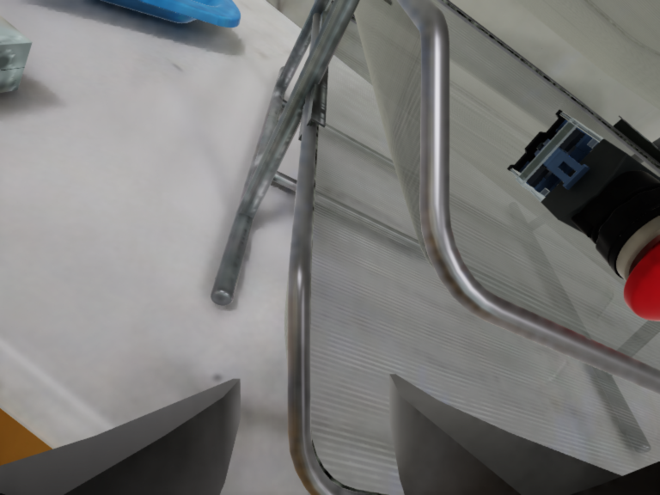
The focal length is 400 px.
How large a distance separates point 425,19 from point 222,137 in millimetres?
187

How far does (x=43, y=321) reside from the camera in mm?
127

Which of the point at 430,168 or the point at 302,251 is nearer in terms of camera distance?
the point at 430,168

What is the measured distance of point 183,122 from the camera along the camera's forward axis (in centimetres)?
23.4

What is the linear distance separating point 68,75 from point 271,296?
0.518 feet

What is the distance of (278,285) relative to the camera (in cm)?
18.9

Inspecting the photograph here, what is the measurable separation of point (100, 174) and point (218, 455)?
146 mm

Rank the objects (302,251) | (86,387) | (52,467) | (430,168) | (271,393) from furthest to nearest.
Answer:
(271,393) > (86,387) > (302,251) > (430,168) > (52,467)

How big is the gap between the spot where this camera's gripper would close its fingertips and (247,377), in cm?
6.3

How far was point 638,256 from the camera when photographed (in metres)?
0.12

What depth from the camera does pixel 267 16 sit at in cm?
44.3

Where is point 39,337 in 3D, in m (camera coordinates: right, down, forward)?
(-0.089, 0.028, 0.123)

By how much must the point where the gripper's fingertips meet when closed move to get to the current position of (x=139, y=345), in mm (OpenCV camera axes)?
(-61, -4, 43)

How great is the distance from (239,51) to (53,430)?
1.029 ft

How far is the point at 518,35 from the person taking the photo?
413 mm

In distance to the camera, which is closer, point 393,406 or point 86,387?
point 393,406

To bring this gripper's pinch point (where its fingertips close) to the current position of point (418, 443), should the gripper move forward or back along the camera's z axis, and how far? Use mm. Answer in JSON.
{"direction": "back", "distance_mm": 24}

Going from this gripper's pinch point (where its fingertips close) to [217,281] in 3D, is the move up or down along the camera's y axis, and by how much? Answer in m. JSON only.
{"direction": "up", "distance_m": 0.024}

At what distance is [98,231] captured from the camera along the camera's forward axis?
0.519ft

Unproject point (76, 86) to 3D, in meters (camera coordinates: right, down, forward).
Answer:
(-0.130, -0.083, 0.206)

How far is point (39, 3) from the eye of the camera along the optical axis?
0.777 feet

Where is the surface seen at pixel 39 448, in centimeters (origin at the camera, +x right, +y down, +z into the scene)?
(-48.3, 33.4, 67.0)

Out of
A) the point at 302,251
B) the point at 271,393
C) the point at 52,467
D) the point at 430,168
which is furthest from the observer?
the point at 271,393

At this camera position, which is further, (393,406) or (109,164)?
(109,164)

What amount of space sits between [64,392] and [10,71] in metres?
0.14

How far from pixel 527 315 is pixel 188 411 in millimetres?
65

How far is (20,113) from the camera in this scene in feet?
0.58
